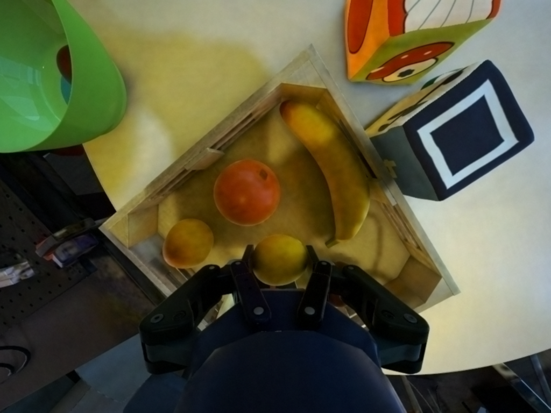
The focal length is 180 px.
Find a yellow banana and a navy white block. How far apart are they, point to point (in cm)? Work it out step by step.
Yellow banana: at (321, 132), depth ≈ 17.4 cm
Navy white block: at (431, 136), depth ≈ 13.5 cm
Gap in the image plane ≈ 7.7 cm
Depth gap = 17.4 − 13.5 = 3.9 cm
Distance = √(gap in the image plane² + depth gap²) = √(7.7² + 3.9²) = 8.6 cm
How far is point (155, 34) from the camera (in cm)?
19.6
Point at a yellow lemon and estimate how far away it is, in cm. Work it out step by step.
Pixel: (289, 260)
Opposite edges: (252, 260), (307, 260)
Apparent span = 307 − 252 = 55 px
Real span ≈ 5.2 cm
Depth = focal length × real span ÷ apparent span = 180 × 5.2 ÷ 55 = 17.0 cm
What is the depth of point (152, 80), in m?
0.21
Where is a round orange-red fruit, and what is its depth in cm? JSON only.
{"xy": [240, 194], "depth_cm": 16.1}
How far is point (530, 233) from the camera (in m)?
0.24
